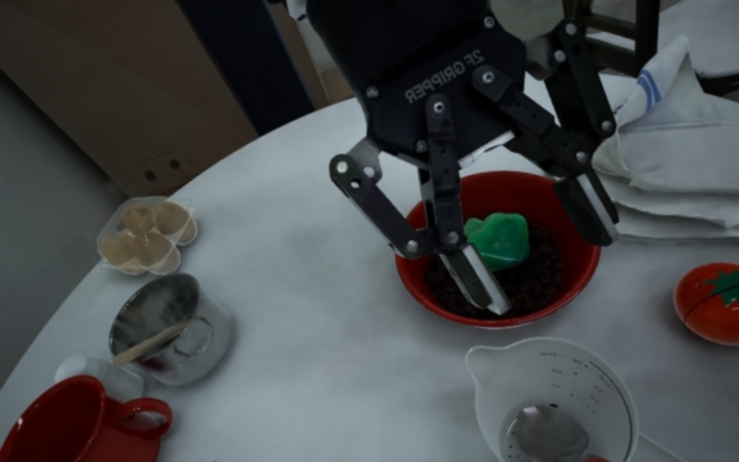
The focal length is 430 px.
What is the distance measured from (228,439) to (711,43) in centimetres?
132.8

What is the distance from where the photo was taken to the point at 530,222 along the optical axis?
1.305 ft

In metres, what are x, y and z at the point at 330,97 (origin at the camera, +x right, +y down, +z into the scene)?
(-0.103, -0.352, 1.130)

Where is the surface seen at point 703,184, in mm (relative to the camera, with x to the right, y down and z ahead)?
(286, -40, 365)

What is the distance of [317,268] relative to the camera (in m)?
0.471

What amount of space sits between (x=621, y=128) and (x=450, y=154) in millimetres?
367

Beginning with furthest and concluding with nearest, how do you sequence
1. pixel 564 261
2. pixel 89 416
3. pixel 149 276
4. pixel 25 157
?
1. pixel 25 157
2. pixel 149 276
3. pixel 89 416
4. pixel 564 261

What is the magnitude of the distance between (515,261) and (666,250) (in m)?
0.138

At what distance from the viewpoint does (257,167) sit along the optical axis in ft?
2.096

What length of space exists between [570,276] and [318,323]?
9.13 inches

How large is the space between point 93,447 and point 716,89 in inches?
53.86

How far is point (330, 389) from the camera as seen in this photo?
37.3 cm

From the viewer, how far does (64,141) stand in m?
1.010

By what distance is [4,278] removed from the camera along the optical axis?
2.448 ft

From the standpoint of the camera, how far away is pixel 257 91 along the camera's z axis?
965 mm

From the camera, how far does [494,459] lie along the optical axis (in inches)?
11.85

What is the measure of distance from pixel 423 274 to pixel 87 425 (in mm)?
339

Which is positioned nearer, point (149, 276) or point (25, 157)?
point (149, 276)

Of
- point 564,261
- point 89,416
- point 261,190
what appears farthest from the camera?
point 261,190

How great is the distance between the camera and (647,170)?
39.4cm

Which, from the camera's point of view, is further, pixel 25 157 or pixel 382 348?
pixel 25 157

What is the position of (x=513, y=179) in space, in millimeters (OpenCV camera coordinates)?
(133, -48, 396)

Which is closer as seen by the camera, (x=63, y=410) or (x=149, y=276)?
(x=63, y=410)
